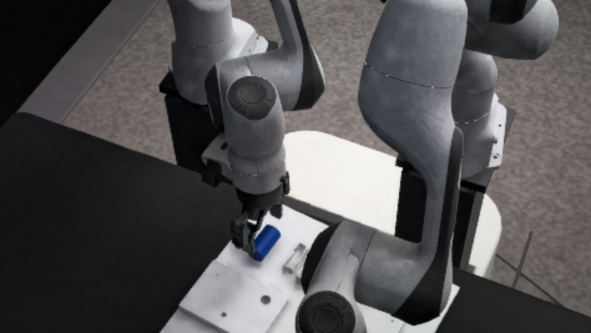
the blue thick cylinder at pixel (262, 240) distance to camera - 1.57 metres
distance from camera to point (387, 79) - 1.07 metres
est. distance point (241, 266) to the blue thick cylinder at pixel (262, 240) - 0.06 metres
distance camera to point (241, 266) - 1.57 metres
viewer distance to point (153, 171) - 1.72 metres
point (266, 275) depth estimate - 1.56 metres
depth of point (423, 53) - 1.05 metres
